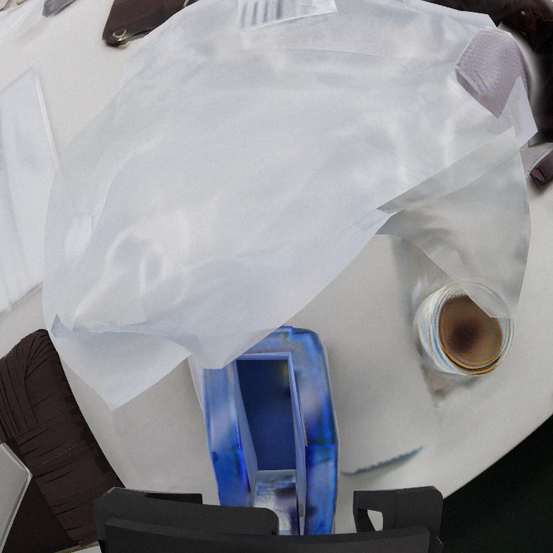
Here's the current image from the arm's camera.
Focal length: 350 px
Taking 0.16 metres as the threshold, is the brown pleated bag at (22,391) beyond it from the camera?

Yes.

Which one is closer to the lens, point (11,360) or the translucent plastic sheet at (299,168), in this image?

translucent plastic sheet at (299,168)

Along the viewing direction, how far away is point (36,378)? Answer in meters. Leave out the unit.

0.224

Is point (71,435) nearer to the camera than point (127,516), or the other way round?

point (127,516)

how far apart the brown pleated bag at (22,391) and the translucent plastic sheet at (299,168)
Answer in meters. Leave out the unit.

0.260

